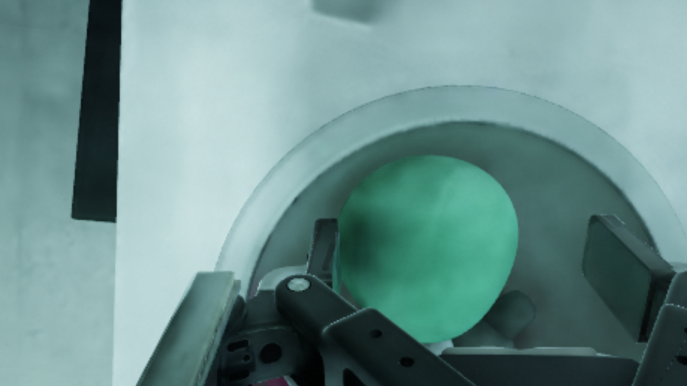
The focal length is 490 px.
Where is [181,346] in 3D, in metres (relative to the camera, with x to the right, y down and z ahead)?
(-0.030, 0.028, 0.090)

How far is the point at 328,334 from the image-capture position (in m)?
0.095

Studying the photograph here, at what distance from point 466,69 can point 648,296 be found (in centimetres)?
8.4

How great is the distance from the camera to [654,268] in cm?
12.1

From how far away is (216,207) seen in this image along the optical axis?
155 millimetres

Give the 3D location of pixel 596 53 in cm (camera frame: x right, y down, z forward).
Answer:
(8.3, -4.6, 16.2)

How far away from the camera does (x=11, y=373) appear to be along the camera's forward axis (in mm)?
584

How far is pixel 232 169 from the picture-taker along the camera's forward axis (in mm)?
156

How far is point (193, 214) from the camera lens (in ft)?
0.509

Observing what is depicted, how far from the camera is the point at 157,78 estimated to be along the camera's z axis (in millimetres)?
154

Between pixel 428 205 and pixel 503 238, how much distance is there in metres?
0.027

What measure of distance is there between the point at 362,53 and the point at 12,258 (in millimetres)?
591

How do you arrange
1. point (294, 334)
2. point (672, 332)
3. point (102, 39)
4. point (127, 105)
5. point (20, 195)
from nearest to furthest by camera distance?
point (672, 332), point (294, 334), point (127, 105), point (102, 39), point (20, 195)

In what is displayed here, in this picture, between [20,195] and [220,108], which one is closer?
[220,108]

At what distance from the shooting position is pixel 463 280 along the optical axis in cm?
15.0

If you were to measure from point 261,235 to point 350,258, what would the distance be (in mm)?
30

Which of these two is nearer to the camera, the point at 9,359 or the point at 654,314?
the point at 654,314

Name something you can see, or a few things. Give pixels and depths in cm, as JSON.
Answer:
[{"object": "green ball toy", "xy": [422, 238], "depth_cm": 14.8}]
